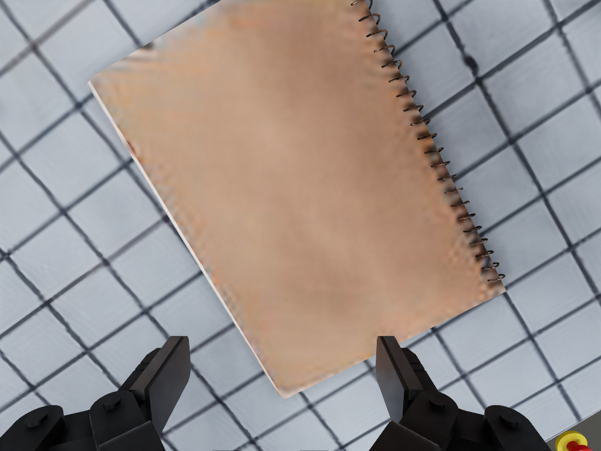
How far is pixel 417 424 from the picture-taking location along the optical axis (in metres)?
0.089

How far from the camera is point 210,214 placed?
17.7 centimetres

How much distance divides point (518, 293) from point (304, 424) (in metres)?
0.165

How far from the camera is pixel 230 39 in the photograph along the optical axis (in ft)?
0.529

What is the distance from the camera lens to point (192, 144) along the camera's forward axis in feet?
0.559

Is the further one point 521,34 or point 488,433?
point 521,34

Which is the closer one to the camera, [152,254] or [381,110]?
[381,110]

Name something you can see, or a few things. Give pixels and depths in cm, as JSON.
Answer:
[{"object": "brown spiral notebook", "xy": [257, 201], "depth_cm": 17.6}]

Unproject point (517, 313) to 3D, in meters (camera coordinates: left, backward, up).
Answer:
(-0.139, -0.201, -0.056)

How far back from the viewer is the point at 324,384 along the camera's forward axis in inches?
8.25

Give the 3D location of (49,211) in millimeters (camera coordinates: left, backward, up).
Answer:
(151, -189, 8)

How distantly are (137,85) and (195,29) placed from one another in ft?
0.137

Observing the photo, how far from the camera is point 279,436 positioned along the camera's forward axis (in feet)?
0.710

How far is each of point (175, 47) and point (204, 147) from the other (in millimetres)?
52

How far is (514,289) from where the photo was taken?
0.651ft

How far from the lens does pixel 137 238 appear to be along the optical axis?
0.192m

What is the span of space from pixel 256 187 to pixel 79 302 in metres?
0.138

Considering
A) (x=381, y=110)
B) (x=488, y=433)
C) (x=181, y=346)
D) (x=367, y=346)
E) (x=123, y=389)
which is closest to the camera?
(x=488, y=433)
